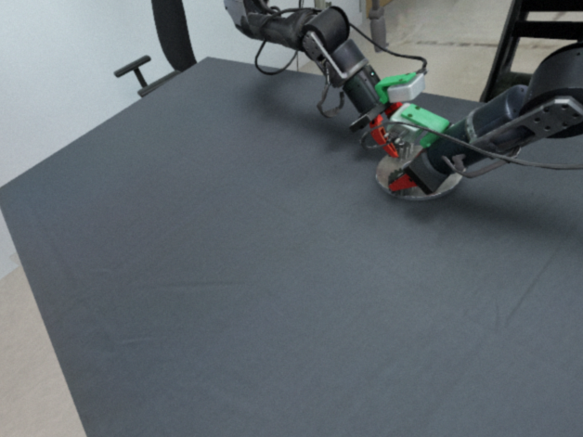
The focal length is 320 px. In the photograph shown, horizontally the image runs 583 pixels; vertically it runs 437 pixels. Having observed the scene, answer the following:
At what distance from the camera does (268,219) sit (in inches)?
23.45

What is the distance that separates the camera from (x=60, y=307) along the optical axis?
0.54 metres

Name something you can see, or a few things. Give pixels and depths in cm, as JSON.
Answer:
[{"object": "office chair", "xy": [171, 43], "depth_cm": 174.3}]

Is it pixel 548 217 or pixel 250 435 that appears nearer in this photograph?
pixel 250 435

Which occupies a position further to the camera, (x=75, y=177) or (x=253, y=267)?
(x=75, y=177)

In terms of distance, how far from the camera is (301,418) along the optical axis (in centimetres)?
36.2

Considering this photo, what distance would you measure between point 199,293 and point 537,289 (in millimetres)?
461

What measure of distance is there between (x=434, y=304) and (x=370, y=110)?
0.33 metres

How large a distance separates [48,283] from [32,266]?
0.09 m

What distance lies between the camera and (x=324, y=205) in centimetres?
59.2

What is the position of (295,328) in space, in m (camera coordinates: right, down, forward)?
(0.002, 0.154, 0.439)

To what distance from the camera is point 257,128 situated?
2.706 feet

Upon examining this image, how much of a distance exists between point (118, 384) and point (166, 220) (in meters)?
0.33

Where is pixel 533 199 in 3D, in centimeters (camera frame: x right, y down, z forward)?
(34.8, -2.5, 51.7)

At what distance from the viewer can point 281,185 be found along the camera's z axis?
2.149ft

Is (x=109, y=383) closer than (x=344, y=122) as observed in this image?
Yes

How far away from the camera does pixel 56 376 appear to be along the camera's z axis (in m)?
1.42

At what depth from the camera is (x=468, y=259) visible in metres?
0.47
